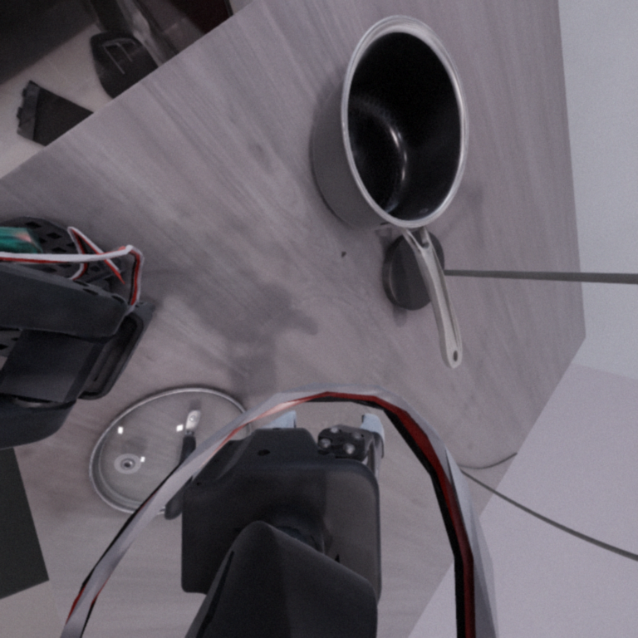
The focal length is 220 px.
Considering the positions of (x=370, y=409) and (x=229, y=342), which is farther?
(x=370, y=409)

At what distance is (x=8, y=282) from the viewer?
0.07 metres

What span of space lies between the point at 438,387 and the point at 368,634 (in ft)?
1.59

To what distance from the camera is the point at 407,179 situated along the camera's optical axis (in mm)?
291

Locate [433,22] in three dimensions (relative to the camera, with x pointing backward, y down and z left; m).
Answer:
(-0.276, -0.370, -0.142)

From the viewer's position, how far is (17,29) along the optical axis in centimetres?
51.3

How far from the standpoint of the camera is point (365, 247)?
30.0 centimetres

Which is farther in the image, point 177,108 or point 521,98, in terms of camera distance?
point 521,98

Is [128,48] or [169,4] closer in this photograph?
[169,4]

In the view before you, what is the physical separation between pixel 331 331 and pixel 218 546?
243mm

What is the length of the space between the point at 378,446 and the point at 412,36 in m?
0.31

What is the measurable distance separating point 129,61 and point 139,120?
0.87m

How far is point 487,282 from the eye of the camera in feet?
1.48

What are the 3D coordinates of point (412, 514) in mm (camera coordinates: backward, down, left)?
(-510, 451, -215)

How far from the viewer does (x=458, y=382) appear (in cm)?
48.1

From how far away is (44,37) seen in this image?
56.0cm

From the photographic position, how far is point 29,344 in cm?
8.7
